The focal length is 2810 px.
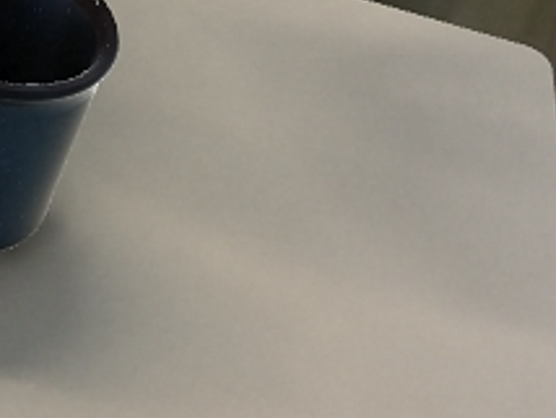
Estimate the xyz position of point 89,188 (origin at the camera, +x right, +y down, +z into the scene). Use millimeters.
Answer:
(-81, -9, 1208)

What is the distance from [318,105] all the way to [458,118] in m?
0.07

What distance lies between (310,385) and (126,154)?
147mm

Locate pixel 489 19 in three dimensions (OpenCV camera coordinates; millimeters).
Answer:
(171, -154, 2268)

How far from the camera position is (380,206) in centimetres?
126.7

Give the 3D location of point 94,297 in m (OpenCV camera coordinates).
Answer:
(-0.075, 0.036, 1.156)

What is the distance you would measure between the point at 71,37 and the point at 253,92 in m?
0.16

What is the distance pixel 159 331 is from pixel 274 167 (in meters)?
0.14

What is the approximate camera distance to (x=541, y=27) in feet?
6.92

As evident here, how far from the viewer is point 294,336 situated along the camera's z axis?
1179mm

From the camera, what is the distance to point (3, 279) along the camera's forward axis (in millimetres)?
1146

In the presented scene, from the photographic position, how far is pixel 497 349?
1.22 m

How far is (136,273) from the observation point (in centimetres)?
117.6

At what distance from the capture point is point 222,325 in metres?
1.17

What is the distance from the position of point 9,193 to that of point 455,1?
1308 mm

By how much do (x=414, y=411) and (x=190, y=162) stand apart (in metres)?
0.16

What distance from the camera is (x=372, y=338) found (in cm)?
119.5

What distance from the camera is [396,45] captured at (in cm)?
136.8
